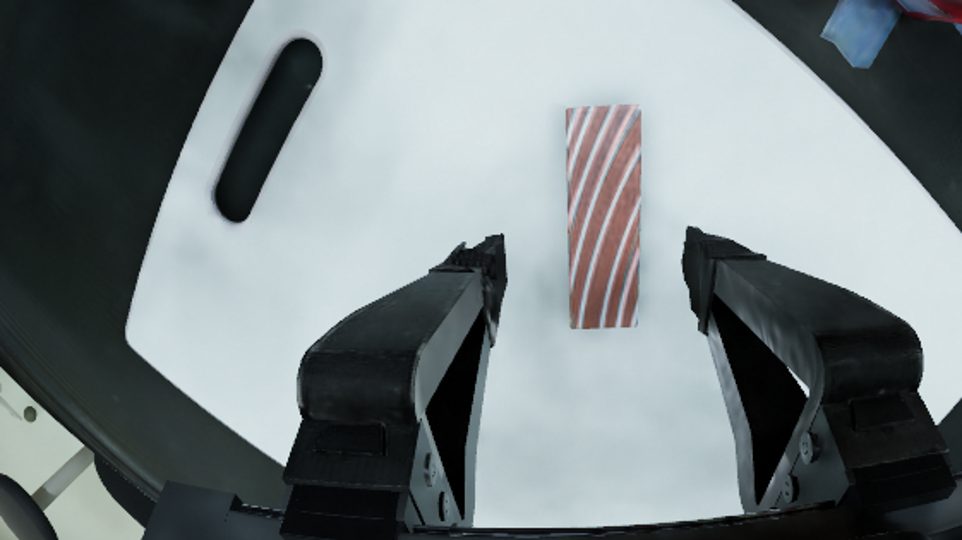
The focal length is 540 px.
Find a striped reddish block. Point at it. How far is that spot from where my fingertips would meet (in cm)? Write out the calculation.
Where the fingertips would meet: at (592, 243), depth ≈ 15.1 cm
Striped reddish block: at (597, 273), depth ≈ 18.4 cm
Ahead = object depth − fingertip depth = 18.4 − 15.1 = 3.3 cm
Right of the fingertips ≈ 0.3 cm
Down from the fingertips ≈ 0.9 cm
Straight-line distance = √(ahead² + right² + down²) = √(3.3² + 0.3² + 0.9²) = 3.4 cm
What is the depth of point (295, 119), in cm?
18.6
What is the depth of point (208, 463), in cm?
23.8
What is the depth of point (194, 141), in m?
0.181
